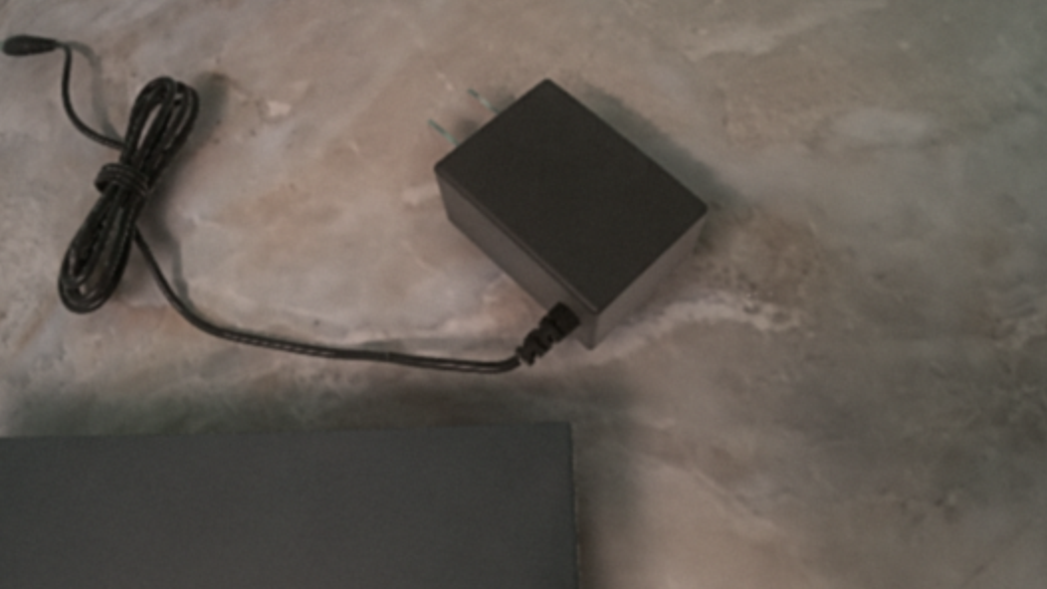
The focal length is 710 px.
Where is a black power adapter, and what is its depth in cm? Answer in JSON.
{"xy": [554, 243], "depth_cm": 14.0}
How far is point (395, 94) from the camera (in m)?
0.179
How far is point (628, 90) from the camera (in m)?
0.179
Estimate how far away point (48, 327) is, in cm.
16.2
